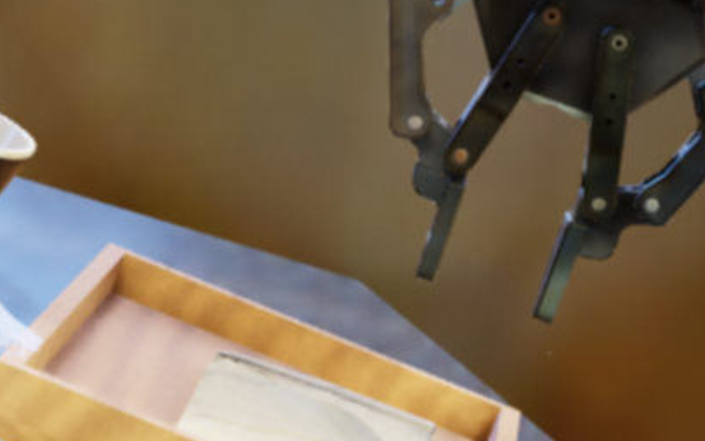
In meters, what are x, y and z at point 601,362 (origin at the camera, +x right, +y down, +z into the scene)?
(0.176, 0.100, 2.539)

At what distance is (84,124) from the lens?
2327 millimetres

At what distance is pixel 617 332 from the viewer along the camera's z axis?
2.536 m

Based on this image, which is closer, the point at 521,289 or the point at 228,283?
the point at 228,283

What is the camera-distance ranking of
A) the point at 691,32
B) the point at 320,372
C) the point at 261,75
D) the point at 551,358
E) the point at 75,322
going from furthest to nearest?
the point at 551,358 → the point at 261,75 → the point at 320,372 → the point at 75,322 → the point at 691,32

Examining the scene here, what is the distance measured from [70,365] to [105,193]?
1.046 metres

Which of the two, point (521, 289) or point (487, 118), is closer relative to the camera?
point (487, 118)

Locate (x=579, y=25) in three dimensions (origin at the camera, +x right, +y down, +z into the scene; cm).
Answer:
(7.9, -6.8, 125.0)

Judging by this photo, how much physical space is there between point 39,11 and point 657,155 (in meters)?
0.472

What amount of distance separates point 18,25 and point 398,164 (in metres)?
0.293

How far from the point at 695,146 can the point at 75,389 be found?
0.763 feet

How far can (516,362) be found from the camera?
8.239 ft

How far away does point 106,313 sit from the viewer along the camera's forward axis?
1.415m

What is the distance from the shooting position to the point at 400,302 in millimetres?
2460

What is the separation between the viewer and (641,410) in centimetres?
256.5

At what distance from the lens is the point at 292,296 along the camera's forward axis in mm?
1646

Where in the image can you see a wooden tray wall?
(467, 407)

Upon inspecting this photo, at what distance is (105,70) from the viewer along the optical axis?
2.321m
